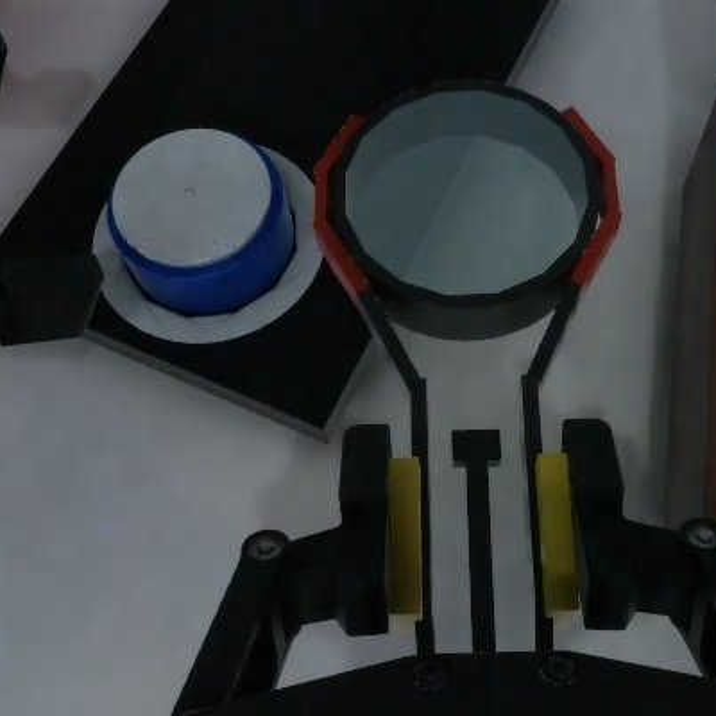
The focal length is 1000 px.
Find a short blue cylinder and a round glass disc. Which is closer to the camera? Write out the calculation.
Short blue cylinder: at (222, 219), depth ≈ 24.2 cm
Round glass disc: at (507, 240), depth ≈ 19.4 cm
Depths: 19.4 < 24.2
Closer to the camera: round glass disc
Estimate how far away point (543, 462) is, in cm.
16.6
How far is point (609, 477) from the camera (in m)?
0.159
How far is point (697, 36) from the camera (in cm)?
30.3
